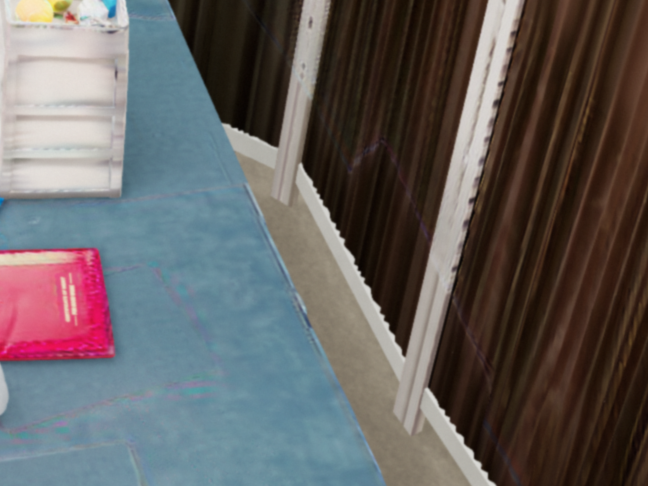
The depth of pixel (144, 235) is 7 feet.
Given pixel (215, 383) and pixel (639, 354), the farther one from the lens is pixel (639, 354).
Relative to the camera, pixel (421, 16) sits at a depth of 9 feet.
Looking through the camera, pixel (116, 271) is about 7 feet away.
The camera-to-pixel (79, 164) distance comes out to 7 feet.
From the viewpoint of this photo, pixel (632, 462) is 8 feet away.
